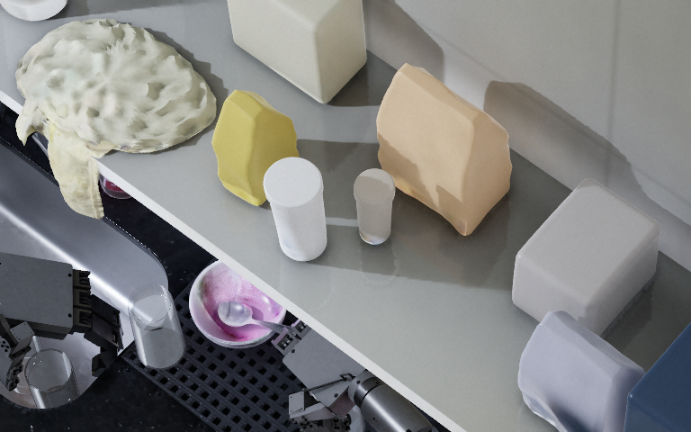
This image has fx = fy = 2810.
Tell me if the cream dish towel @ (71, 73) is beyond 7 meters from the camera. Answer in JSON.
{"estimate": false}
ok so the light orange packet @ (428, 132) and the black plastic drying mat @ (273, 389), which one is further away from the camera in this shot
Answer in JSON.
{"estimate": "black plastic drying mat"}
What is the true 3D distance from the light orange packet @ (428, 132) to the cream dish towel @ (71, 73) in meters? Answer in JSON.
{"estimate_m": 0.4}
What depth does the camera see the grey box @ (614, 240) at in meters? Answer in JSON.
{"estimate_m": 2.9}
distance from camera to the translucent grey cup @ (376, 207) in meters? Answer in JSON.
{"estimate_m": 3.0}
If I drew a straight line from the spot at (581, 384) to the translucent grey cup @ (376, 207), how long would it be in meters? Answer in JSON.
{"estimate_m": 0.3}
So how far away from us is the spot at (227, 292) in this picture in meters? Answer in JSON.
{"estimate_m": 3.6}
